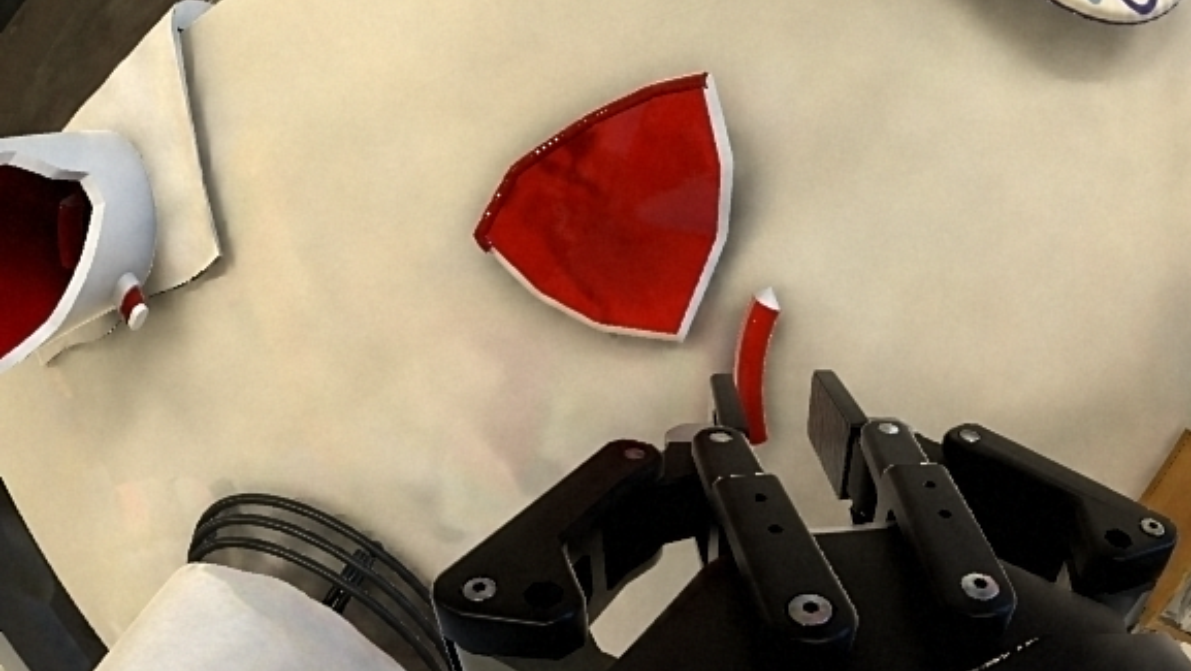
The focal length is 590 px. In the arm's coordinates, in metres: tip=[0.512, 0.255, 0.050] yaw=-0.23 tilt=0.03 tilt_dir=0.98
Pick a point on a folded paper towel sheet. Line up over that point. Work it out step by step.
Folded paper towel sheet: pixel (147, 100)
Going straight down, the gripper lands at: (757, 376)
Offset right in the picture ≈ -0.244 m
Offset up in the picture ≈ 0.116 m
Picture right, in the arm's axes = (cos(yaw), sin(yaw)) = (cos(-0.23), sin(-0.23)) = (0.974, -0.228)
Picture up, in the arm's axes = (-sin(yaw), cos(yaw)) = (0.228, 0.974)
Move = offset right × picture right + offset up × picture up = -0.244 × (0.974, -0.228) + 0.116 × (0.228, 0.974) = (-0.211, 0.169) m
Goal = tip + move = (0.512, 0.255) + (-0.211, 0.169) = (0.301, 0.424) m
Length of the move = √((-0.211)² + 0.169²) = 0.270 m
Already lined up (within 0.02 m)? 0.270 ≥ 0.02, so no
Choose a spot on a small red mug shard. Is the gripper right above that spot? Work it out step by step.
Small red mug shard: pixel (754, 325)
Going straight down, the gripper lands at: (757, 376)
Offset right in the picture ≈ -0.002 m
Offset up in the picture ≈ 0.017 m
Picture right, in the arm's axes = (cos(yaw), sin(yaw)) = (cos(-0.23), sin(-0.23)) = (0.974, -0.228)
Picture up, in the arm's axes = (-sin(yaw), cos(yaw)) = (0.228, 0.974)
Move = offset right × picture right + offset up × picture up = -0.002 × (0.974, -0.228) + 0.017 × (0.228, 0.974) = (0.002, 0.017) m
Goal = tip + move = (0.512, 0.255) + (0.002, 0.017) = (0.514, 0.272) m
Length of the move = √(0.002² + 0.017²) = 0.017 m
Lined up (within 0.02 m)? 0.017 < 0.02, so yes
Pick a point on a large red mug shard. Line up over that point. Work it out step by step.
Large red mug shard: pixel (593, 211)
Going straight down, the gripper lands at: (757, 376)
Offset right in the picture ≈ -0.054 m
Offset up in the picture ≈ 0.053 m
Picture right, in the arm's axes = (cos(yaw), sin(yaw)) = (cos(-0.23), sin(-0.23)) = (0.974, -0.228)
Picture up, in the arm's axes = (-sin(yaw), cos(yaw)) = (0.228, 0.974)
Move = offset right × picture right + offset up × picture up = -0.054 × (0.974, -0.228) + 0.053 × (0.228, 0.974) = (-0.041, 0.064) m
Goal = tip + move = (0.512, 0.255) + (-0.041, 0.064) = (0.471, 0.319) m
Length of the move = √((-0.041)² + 0.064²) = 0.076 m
Already lined up (within 0.02 m)? 0.076 ≥ 0.02, so no
